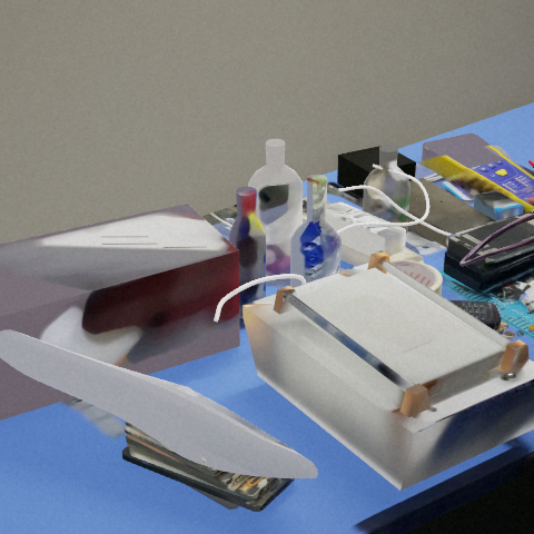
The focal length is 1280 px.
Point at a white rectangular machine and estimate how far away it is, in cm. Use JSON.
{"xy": [416, 369], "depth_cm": 125.2}
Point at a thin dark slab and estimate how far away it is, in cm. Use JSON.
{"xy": [204, 487], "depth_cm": 127.2}
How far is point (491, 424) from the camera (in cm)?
125.8
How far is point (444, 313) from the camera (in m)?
1.336
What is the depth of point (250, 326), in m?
1.401
